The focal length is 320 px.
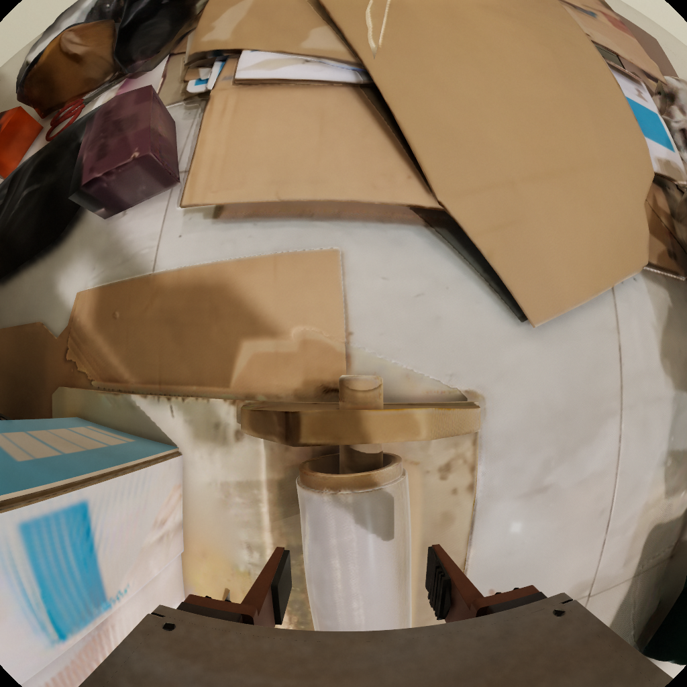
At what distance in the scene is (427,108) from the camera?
0.781 ft

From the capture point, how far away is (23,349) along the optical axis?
0.29 m

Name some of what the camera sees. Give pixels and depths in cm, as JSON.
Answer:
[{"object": "large cardboard sheet", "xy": [547, 141], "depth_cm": 25.1}, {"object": "white film roll", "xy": [352, 580], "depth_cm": 16.2}, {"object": "dark purple box", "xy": [136, 120], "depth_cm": 24.5}, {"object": "red-handled scissors", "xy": [54, 123], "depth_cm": 35.8}, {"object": "brown rounded package", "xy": [78, 88], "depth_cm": 34.3}]

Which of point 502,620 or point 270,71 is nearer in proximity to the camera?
point 502,620

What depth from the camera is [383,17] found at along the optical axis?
21.6 centimetres

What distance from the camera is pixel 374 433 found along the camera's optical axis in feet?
0.59

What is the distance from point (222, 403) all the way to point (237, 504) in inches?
3.51

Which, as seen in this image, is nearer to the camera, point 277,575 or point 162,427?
point 277,575

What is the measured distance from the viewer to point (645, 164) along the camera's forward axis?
0.25 metres

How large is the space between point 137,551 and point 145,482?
5.6 centimetres

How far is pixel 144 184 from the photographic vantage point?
0.938 feet

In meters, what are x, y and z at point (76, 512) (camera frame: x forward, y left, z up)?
(0.119, 0.148, -0.093)

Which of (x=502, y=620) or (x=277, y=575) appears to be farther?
(x=277, y=575)

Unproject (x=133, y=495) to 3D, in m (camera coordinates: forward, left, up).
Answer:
(0.176, 0.146, -0.106)

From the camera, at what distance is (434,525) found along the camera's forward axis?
0.779 feet

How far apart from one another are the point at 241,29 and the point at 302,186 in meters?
0.24

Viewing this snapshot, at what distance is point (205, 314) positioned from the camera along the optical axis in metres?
0.29

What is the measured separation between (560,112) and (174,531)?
58.8 centimetres
